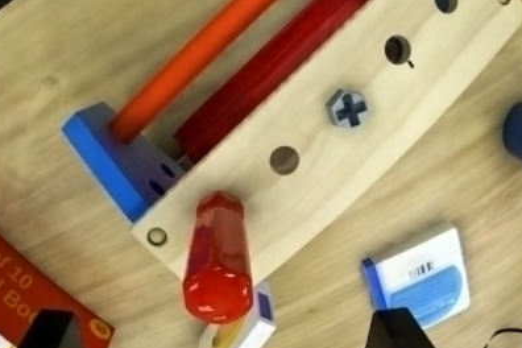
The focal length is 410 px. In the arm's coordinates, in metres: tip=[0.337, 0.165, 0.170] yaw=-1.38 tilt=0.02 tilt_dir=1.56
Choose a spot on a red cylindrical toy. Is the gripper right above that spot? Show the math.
Red cylindrical toy: at (216, 231)
Where the gripper would land: (225, 171)
Offset right in the picture ≈ -0.004 m
Offset up in the picture ≈ -0.008 m
Picture right, in the arm's axes = (cos(yaw), sin(yaw)) = (cos(-1.38), sin(-1.38)) = (0.190, -0.982)
Picture up, in the arm's axes = (-sin(yaw), cos(yaw)) = (0.982, 0.190)
Move = offset right * picture right + offset up * picture up = -0.004 * (0.190, -0.982) + (-0.008) * (0.982, 0.190) = (-0.009, 0.002) m
Goal = tip + move = (0.337, 0.165) + (-0.009, 0.002) = (0.328, 0.167) m
Distance to move = sqrt((-0.009)^2 + 0.002^2) = 0.009 m
Lined up (within 0.02 m)? 0.009 < 0.02, so yes
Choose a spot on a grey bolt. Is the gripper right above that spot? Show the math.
Grey bolt: at (356, 111)
Where the gripper would land: (225, 171)
Offset right in the picture ≈ 0.063 m
Offset up in the picture ≈ 0.031 m
Picture right, in the arm's axes = (cos(yaw), sin(yaw)) = (cos(-1.38), sin(-1.38)) = (0.190, -0.982)
Picture up, in the arm's axes = (-sin(yaw), cos(yaw)) = (0.982, 0.190)
Move = offset right * picture right + offset up * picture up = 0.063 * (0.190, -0.982) + 0.031 * (0.982, 0.190) = (0.042, -0.056) m
Goal = tip + move = (0.337, 0.165) + (0.042, -0.056) = (0.379, 0.109) m
Distance to move = sqrt(0.042^2 + (-0.056)^2) = 0.070 m
Lined up (within 0.02 m)? 0.070 >= 0.02, so no
